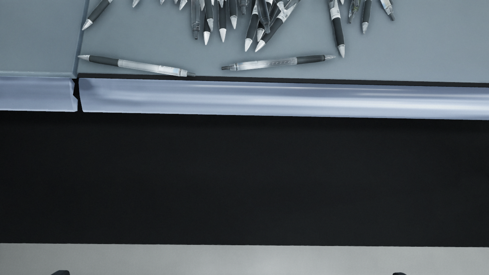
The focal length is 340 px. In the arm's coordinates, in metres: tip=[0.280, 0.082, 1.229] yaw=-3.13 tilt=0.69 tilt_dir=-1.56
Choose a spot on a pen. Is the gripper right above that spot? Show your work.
Pen: pixel (337, 16)
Spot straight below the gripper: (229, 248)
Offset right in the picture ≈ 0.129 m
Offset up in the picture ≈ 0.292 m
Picture right, in the arm's axes = (cos(yaw), sin(yaw)) = (cos(-3.13), sin(-3.13)) = (-1.000, -0.012)
Picture up, in the arm's axes = (-sin(yaw), cos(yaw)) = (0.012, -1.000)
Move = offset right × picture right + offset up × picture up = 0.129 × (-1.000, -0.012) + 0.292 × (0.012, -1.000) = (-0.125, -0.294) m
Goal = tip + move = (0.280, 0.082) + (-0.125, -0.294) = (0.155, -0.212) m
Distance to move = √((-0.125)² + (-0.294)²) = 0.319 m
Lined up (within 0.02 m)? 0.319 ≥ 0.02, so no
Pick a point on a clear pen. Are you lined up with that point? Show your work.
Clear pen: pixel (279, 61)
Spot straight below the gripper: (229, 248)
Offset right in the picture ≈ 0.055 m
Offset up in the picture ≈ 0.225 m
Picture right, in the arm's axes = (cos(yaw), sin(yaw)) = (cos(-3.13), sin(-3.13)) = (-1.000, -0.012)
Picture up, in the arm's axes = (-sin(yaw), cos(yaw)) = (0.012, -1.000)
Move = offset right × picture right + offset up × picture up = 0.055 × (-1.000, -0.012) + 0.225 × (0.012, -1.000) = (-0.052, -0.226) m
Goal = tip + move = (0.280, 0.082) + (-0.052, -0.226) = (0.228, -0.144) m
Distance to move = √((-0.052)² + (-0.226)²) = 0.232 m
Lined up (within 0.02 m)? 0.232 ≥ 0.02, so no
